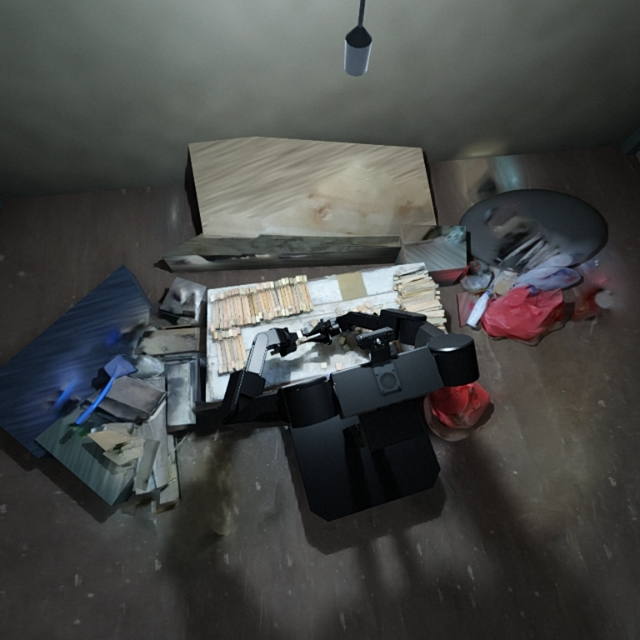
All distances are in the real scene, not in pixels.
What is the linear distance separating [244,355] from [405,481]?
90.6cm

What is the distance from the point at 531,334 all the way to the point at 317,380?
5.355ft

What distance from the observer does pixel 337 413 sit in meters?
0.938

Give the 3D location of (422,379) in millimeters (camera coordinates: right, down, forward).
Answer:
(252, 147, 932)

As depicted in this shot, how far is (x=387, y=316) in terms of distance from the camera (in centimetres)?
138.3

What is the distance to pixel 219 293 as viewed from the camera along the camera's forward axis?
5.765 ft

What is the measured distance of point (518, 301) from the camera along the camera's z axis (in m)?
2.003

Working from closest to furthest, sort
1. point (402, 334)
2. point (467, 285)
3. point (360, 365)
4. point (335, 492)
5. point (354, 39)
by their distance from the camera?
1. point (354, 39)
2. point (360, 365)
3. point (402, 334)
4. point (335, 492)
5. point (467, 285)

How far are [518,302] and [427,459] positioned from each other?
969 millimetres

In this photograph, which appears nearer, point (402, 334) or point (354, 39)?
point (354, 39)

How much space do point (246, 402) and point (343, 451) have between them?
0.684 m

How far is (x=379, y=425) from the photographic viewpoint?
100.8 cm

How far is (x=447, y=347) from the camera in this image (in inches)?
37.77

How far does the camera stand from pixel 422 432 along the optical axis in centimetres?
100.3

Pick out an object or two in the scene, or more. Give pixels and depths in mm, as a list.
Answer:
- red plastic bag (523,307): 1977 mm
- grey-brown block (146,393): 1711 mm
- grey slab (177,380): 1837 mm
- clear plastic bag (471,282): 2142 mm

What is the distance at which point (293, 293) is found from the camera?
70.36 inches

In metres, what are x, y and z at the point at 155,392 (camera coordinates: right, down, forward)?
(-0.749, 0.328, 1.714)

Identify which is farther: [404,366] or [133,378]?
[133,378]
